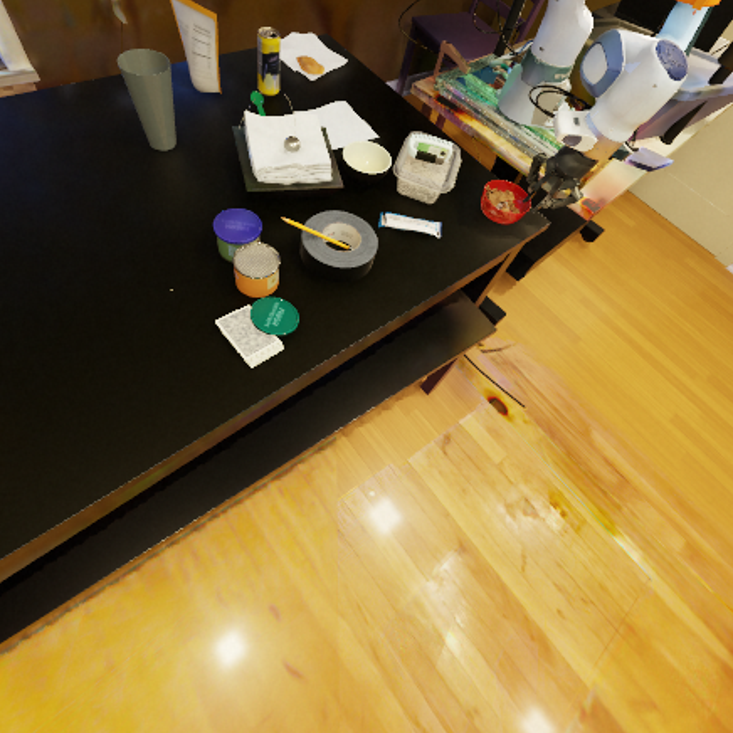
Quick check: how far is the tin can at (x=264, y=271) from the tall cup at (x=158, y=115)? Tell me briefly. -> They're about 44.1 centimetres apart.
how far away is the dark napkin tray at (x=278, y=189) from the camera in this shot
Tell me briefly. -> Somewhere near 86.5 centimetres.
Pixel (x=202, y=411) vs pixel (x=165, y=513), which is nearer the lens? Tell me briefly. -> pixel (x=202, y=411)
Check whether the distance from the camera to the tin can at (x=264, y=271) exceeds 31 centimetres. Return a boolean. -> true
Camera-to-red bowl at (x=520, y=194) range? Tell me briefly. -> Around 103.4 centimetres.
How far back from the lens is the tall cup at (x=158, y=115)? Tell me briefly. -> Roughly 83.1 centimetres.
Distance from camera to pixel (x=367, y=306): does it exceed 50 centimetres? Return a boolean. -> true
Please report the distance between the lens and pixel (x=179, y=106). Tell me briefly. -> The depth is 99.2 centimetres.
